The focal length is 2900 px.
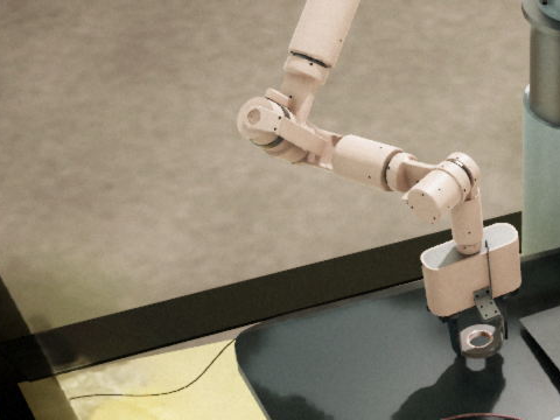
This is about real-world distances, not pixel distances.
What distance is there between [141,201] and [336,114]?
48.1 cm

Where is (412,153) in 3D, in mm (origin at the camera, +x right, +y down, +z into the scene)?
(274, -117, 5996)

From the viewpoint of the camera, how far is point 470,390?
172.30 inches

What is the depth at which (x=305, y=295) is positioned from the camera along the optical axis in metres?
5.653

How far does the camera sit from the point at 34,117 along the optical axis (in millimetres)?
6151

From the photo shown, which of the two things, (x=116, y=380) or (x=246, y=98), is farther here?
(x=246, y=98)

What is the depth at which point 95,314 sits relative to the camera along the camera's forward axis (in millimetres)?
5652

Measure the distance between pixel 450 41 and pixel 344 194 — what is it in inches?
22.29

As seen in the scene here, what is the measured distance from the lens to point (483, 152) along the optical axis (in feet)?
19.645

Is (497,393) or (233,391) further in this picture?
(233,391)

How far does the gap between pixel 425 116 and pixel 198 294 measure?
72.4 cm

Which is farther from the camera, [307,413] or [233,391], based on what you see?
[233,391]

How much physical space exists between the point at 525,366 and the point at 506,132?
1676mm

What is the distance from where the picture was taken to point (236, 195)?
5916 millimetres

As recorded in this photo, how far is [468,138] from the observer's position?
6.026 meters

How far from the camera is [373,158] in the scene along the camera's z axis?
423.5cm

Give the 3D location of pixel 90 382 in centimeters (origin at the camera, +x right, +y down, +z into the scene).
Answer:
(-36.0, 32.6, 550.0)
